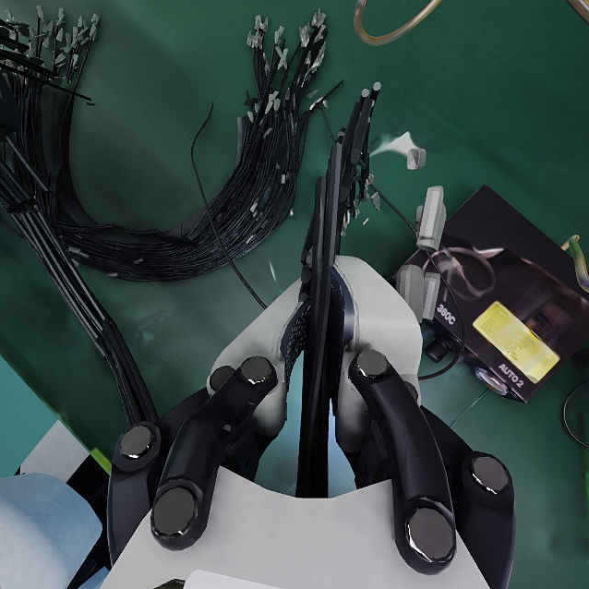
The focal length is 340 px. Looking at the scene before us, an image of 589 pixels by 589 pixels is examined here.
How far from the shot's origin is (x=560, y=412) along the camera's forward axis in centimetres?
49.5

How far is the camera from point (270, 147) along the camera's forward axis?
22.44 inches

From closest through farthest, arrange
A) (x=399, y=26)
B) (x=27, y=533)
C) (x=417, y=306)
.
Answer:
1. (x=417, y=306)
2. (x=27, y=533)
3. (x=399, y=26)

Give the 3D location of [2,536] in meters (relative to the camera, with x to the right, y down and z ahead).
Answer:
(-0.307, 0.255, 0.361)

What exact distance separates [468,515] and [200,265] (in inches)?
20.66

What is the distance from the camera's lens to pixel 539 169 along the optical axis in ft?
1.82

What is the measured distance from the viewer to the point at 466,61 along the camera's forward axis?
1.945 ft

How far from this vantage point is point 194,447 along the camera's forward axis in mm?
65

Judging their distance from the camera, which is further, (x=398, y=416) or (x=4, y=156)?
(x=4, y=156)

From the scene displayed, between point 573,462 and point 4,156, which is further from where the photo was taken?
point 4,156

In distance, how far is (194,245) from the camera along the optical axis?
53.7cm

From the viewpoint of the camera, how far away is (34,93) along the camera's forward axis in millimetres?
581

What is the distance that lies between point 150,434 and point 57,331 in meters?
0.58

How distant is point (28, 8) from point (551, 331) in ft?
3.47

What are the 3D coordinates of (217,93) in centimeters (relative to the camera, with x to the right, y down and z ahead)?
(-13.6, -35.4, 60.6)

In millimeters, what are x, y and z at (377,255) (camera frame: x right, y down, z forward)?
(131, -62, 547)

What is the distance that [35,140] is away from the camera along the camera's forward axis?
0.57m

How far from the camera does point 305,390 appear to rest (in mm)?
122

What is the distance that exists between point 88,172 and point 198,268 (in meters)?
0.26

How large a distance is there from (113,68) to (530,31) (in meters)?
0.74

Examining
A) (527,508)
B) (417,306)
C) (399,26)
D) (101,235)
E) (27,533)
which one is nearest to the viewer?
(417,306)

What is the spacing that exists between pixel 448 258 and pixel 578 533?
1.366 ft
